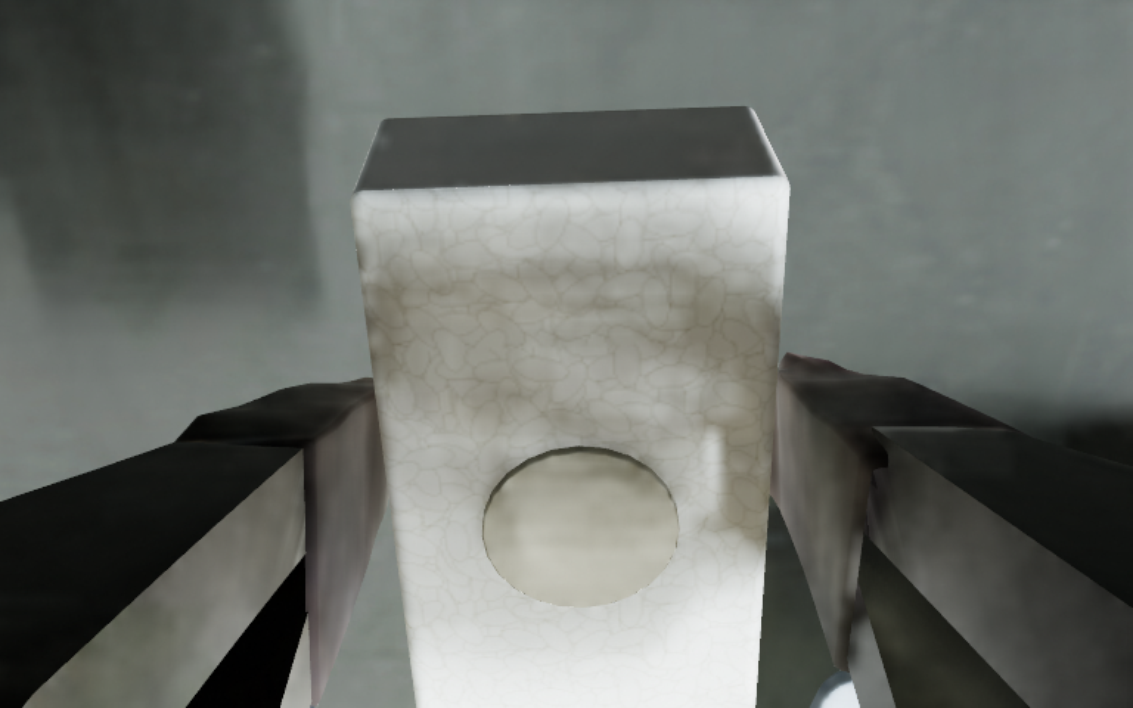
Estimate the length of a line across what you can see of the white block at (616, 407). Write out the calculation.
Physical size ~ 3.6 cm
Edges: (377, 407), (775, 407)
Apparent size = 775 - 377 = 398 px
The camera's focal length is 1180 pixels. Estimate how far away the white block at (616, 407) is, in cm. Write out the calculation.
Depth = focal length * physical size / apparent size = 1180 * 3.6 / 398 = 10.7 cm
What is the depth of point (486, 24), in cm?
19.8
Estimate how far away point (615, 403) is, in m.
0.106
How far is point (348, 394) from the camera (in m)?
0.112
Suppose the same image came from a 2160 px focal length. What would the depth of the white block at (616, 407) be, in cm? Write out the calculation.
Depth = focal length * physical size / apparent size = 2160 * 3.6 / 398 = 19.5 cm
